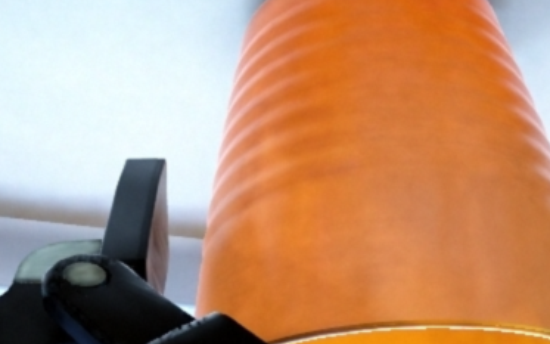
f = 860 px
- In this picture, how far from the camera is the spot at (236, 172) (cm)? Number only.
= 15.3
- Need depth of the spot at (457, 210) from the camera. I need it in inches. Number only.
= 5.2
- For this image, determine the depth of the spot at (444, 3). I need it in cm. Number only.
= 16.4
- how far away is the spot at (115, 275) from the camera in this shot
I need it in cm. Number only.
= 11.2
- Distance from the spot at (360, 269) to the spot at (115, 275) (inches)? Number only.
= 1.4
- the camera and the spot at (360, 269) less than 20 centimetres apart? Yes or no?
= yes
